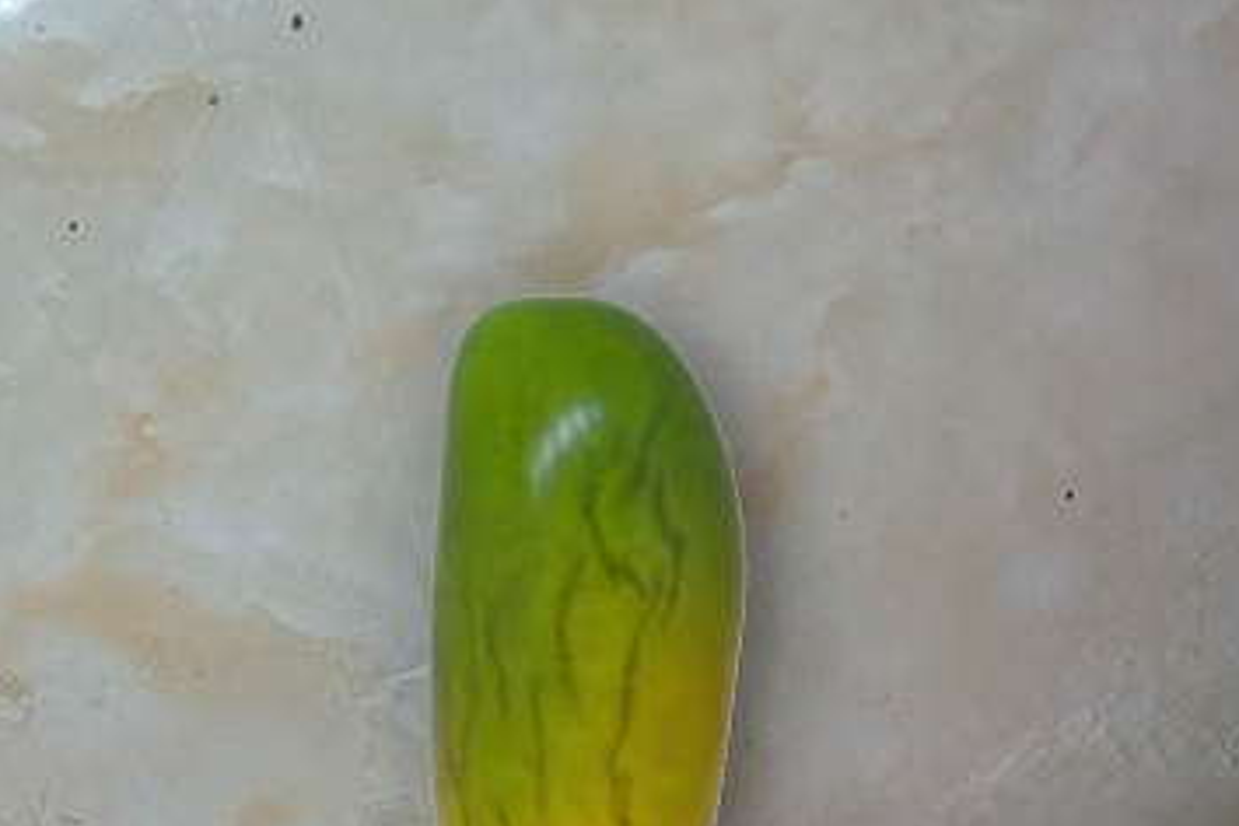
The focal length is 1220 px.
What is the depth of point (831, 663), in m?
0.22
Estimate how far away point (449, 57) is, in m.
0.19
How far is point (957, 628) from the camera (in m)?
0.22
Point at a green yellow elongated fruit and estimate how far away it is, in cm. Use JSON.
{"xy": [596, 491], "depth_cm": 17.3}
